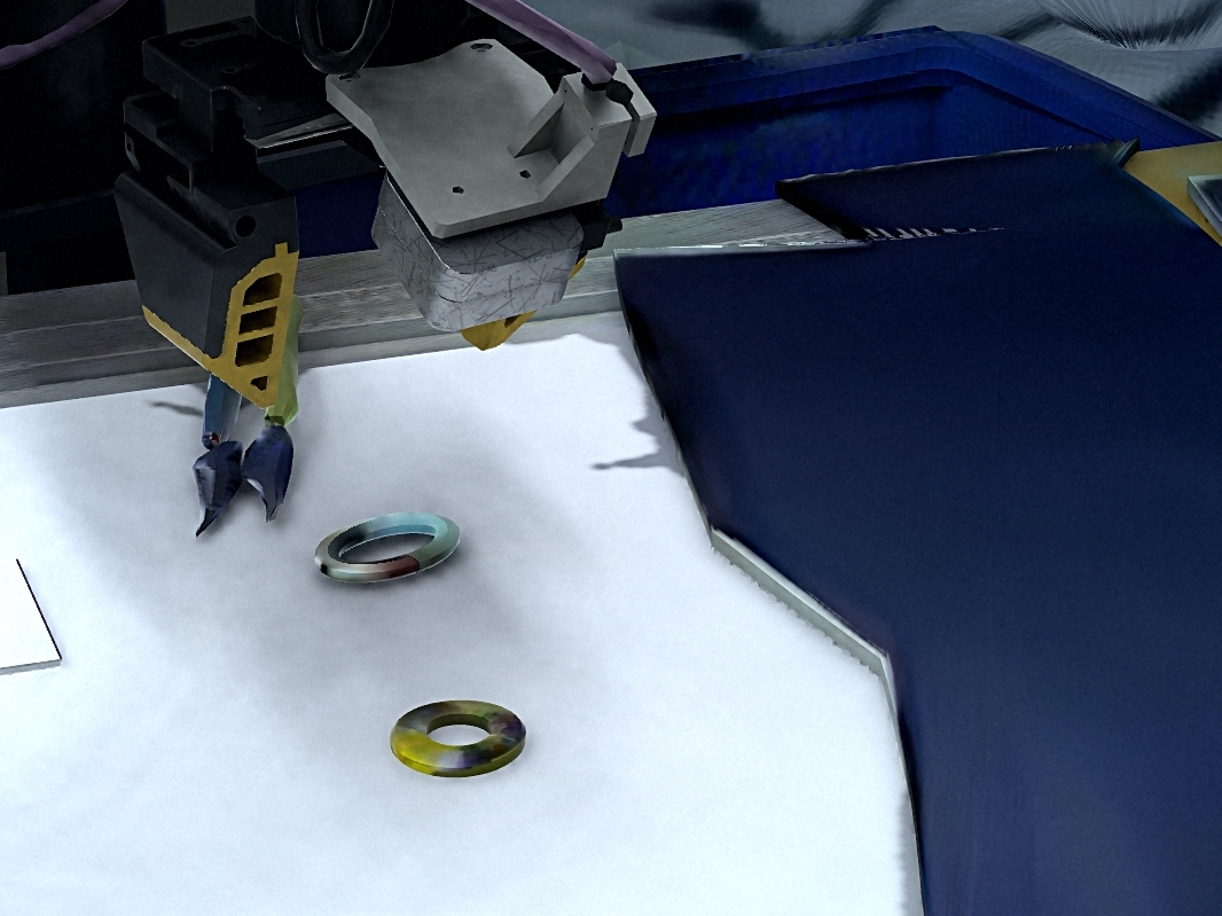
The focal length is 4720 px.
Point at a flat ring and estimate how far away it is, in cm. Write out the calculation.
Location: (500, 737)
Edges: (389, 738), (526, 738)
Size in pixels = 526 - 389 = 137 px
Real size ≈ 3.6 cm
Distance = focal length × real size / size in pixels = 4720 × 3.6 / 137 = 124.0 cm
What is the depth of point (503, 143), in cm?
121.3
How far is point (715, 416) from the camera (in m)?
1.405
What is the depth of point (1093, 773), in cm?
121.8
